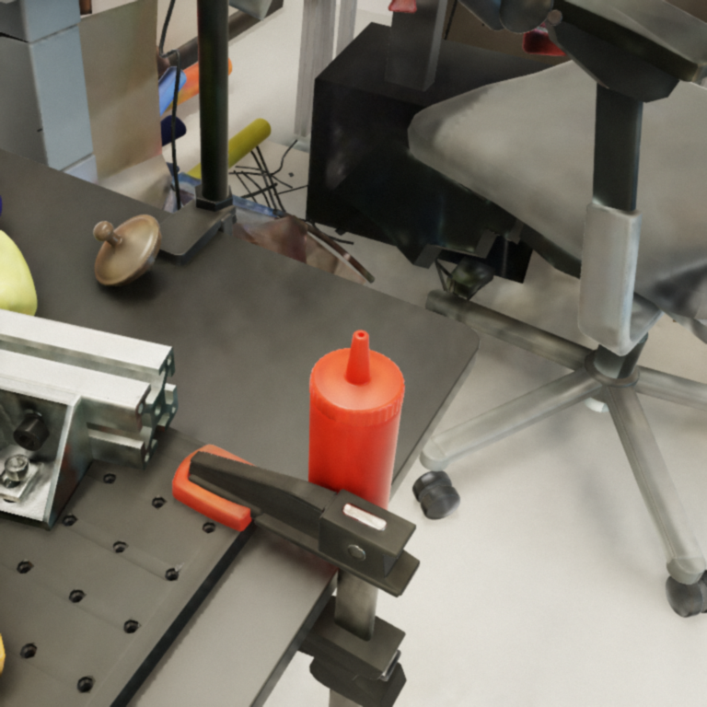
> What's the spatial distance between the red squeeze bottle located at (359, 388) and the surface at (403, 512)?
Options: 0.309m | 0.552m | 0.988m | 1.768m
0.988m
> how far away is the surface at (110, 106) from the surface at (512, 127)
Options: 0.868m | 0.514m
0.514m
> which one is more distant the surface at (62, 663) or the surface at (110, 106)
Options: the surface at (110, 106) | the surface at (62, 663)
the surface at (110, 106)
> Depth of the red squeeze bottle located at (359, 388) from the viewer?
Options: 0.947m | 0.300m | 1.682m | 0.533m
0.300m
